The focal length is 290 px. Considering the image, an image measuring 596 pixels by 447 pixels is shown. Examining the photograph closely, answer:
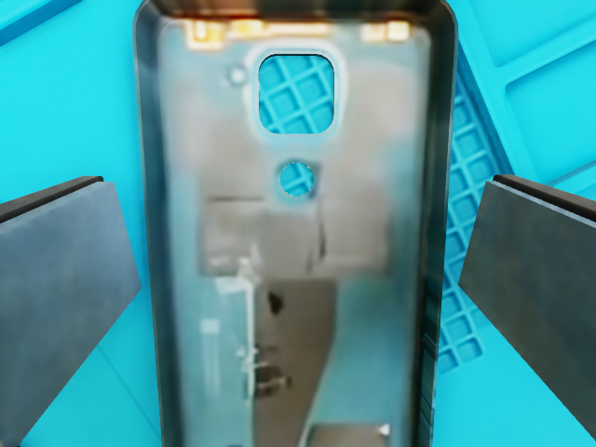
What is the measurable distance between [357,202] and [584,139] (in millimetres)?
65

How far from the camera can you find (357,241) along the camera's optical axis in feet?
0.264

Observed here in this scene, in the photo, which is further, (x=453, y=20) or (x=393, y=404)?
(x=393, y=404)

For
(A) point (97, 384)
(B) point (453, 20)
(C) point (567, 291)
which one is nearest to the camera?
(C) point (567, 291)

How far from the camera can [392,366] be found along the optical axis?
86 mm

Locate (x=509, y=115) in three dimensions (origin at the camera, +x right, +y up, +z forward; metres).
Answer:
(0.055, 0.028, 0.074)

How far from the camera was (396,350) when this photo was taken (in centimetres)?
8.5

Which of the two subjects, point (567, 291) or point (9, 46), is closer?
point (567, 291)

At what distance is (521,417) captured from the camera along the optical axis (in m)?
0.090

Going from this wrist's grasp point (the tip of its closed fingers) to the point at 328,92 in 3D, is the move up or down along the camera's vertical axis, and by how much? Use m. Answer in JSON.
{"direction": "up", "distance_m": 0.038}

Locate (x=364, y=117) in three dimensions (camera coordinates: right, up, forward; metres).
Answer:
(0.018, 0.028, 0.076)

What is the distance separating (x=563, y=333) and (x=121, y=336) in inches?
4.07

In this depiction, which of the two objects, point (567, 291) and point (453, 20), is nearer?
point (567, 291)

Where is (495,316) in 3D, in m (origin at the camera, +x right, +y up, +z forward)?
(0.042, -0.020, 0.061)

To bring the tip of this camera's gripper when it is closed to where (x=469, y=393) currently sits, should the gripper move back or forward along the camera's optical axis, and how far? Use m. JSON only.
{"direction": "forward", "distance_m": 0.020}

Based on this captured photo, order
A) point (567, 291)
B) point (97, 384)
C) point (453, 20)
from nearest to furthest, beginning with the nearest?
1. point (567, 291)
2. point (453, 20)
3. point (97, 384)

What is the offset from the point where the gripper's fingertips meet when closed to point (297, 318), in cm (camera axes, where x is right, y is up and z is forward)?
(-0.1, -2.4, 1.4)

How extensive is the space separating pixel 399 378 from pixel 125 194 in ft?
0.314

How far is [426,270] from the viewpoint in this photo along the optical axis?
80 millimetres

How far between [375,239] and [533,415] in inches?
3.03

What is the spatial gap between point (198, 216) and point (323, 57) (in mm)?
54

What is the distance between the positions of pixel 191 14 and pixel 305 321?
0.086 m

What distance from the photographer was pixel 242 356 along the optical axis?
0.084 m

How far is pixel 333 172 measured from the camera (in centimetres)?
7.8

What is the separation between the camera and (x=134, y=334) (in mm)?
85

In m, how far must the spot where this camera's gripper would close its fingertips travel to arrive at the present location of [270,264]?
0.017

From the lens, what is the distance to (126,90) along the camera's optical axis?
0.248 ft
